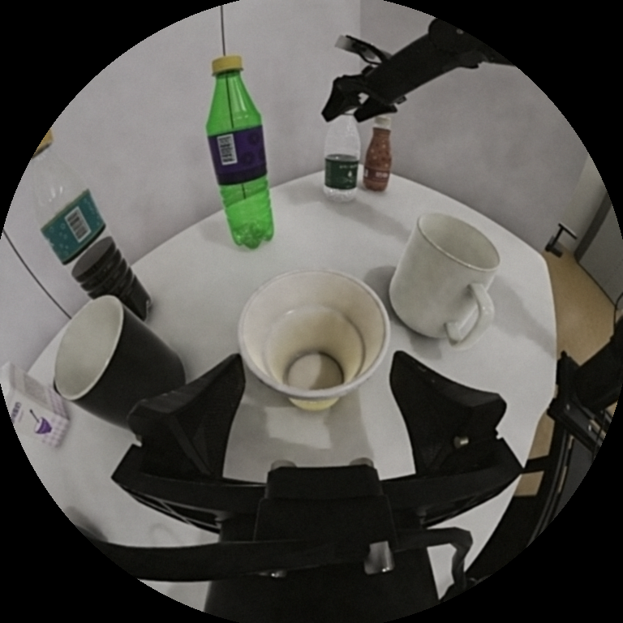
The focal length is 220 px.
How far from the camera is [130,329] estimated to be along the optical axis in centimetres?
10.8

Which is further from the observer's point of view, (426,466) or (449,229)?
(449,229)

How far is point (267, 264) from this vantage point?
26.0cm

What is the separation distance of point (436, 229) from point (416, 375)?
0.17 metres

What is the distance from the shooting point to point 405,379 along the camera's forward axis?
10.1 cm

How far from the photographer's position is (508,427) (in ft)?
0.42

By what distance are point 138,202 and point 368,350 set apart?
37.1 cm

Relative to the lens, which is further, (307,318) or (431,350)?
(431,350)

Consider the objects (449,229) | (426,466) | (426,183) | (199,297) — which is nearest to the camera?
(426,466)

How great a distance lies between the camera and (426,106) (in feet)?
0.99

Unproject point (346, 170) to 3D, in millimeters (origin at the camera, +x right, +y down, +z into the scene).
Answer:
(59, -235, 312)

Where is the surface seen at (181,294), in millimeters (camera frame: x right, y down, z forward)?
(-158, -20, 234)

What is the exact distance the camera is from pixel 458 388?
0.228ft

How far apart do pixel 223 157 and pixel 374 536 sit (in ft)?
0.85

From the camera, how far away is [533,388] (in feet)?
0.48

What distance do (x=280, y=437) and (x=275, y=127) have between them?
1.613 feet

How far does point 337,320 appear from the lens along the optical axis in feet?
0.47
